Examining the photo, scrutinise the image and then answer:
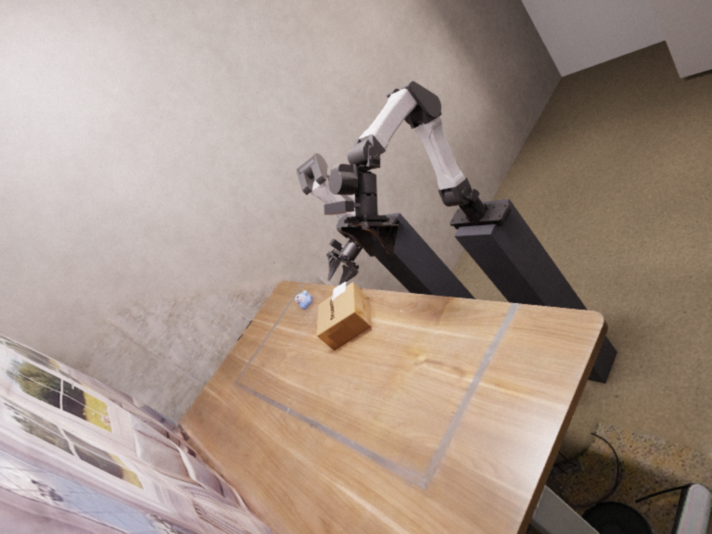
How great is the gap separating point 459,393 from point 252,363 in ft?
3.24

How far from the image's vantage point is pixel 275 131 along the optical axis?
2.13 meters

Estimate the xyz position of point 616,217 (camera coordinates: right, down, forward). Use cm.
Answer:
(125.0, -23.8, 224.4)

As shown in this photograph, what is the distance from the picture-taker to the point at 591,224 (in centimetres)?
231.8

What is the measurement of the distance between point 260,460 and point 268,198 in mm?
1151

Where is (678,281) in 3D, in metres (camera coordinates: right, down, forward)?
(1.262, 0.056, 1.835)

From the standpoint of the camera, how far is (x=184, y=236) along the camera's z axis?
6.276 ft

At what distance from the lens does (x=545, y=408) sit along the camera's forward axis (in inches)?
35.53

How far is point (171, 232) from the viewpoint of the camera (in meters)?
1.88

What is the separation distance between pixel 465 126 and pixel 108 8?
1.95m

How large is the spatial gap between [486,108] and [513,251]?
1838 mm

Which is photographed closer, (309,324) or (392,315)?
(392,315)

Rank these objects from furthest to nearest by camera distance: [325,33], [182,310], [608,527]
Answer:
[325,33] → [182,310] → [608,527]

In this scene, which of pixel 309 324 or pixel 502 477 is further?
pixel 309 324

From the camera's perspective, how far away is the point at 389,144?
8.264 feet

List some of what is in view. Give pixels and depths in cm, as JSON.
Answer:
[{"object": "cardboard packing box", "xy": [349, 321], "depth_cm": 142.6}]

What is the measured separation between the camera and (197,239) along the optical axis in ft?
6.38

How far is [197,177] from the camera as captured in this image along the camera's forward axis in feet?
6.35
